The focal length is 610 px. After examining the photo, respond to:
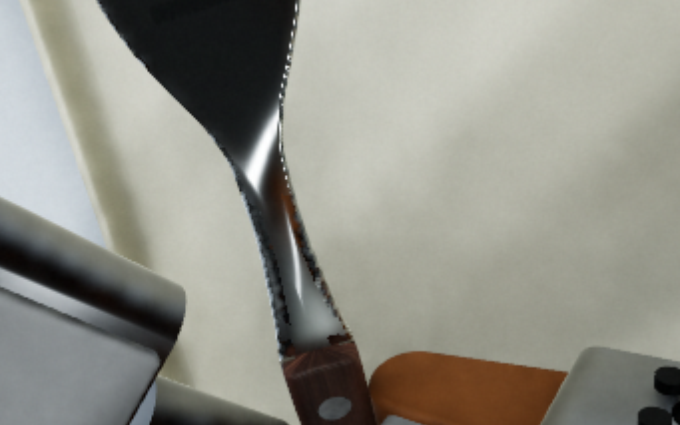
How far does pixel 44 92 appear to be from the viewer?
17.0 centimetres

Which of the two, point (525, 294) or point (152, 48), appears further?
point (525, 294)

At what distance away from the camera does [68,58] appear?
0.157 metres

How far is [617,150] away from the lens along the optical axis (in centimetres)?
16.7

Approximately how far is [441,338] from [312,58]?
3.44 inches

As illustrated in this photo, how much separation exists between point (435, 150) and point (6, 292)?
0.121 meters

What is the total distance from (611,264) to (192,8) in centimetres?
14.3

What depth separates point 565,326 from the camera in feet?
0.590

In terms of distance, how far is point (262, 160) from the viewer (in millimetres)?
79

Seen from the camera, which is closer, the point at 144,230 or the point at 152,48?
the point at 152,48

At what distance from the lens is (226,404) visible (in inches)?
3.98

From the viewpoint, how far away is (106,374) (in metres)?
0.073

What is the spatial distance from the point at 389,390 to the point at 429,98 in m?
0.086

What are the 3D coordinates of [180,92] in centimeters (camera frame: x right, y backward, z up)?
(-1.9, -7.4, 1.4)

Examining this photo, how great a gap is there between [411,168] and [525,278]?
0.045 m

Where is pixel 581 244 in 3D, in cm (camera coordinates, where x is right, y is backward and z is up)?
(6.5, -17.3, -0.9)

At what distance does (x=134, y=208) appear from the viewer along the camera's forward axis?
172 mm

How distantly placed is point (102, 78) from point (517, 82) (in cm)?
10.7

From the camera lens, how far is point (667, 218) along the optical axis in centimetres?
17.1

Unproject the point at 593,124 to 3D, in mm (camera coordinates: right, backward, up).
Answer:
(63, -165, 21)
